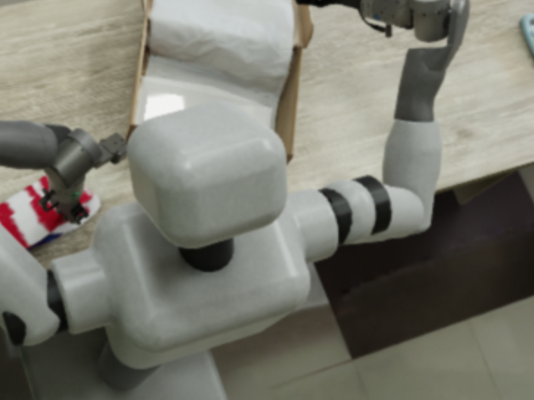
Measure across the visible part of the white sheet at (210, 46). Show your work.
True size ≈ 27.5 cm
Edge pixels: (150, 34), (289, 62)
Size in the image = √((289 - 150)² + (62 - 34)²) = 142 px
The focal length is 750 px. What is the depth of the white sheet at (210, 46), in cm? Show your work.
Depth = focal length × true size / size in the image = 750 × 27.5 / 142 = 145.2 cm
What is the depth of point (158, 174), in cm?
75.8
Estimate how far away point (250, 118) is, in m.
0.799
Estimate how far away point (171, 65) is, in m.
1.516
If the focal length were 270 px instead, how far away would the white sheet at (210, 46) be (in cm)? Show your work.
Depth = focal length × true size / size in the image = 270 × 27.5 / 142 = 52.3 cm
